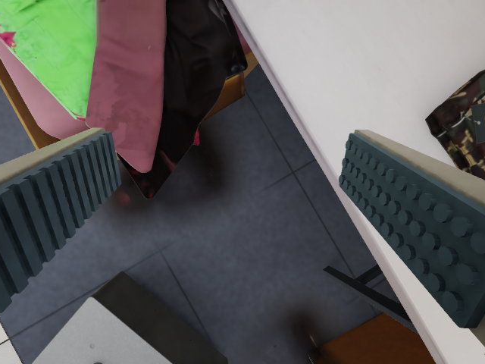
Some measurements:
Operator: Give the lateral move that would center the gripper on the spot at pixel (137, 91). Report lengths in centimetres.
Robot: left by 10.9
Operator: What does the arm have to do, in the gripper's frame, to bring its fingertips to the spot at pixel (78, 83)? Report lengths in centimetres.
Robot: left by 18.9, then up by 0.6, then forward by 23.5
Operator: Which way and how far, horizontally and vertically, to line the fingers up with the spot at pixel (70, 1)? Report lengths in centimetres.
Robot: left by 20.4, then up by 9.8
Operator: Give me the range from the camera to the spot at pixel (137, 91). Report lengths in centimetres. Number only.
Robot: 29.5
Operator: Compute the distance along the gripper's forward axis from the finger tips to the spot at pixel (70, 1). Report lengths in centimetres. Number only.
Robot: 28.5
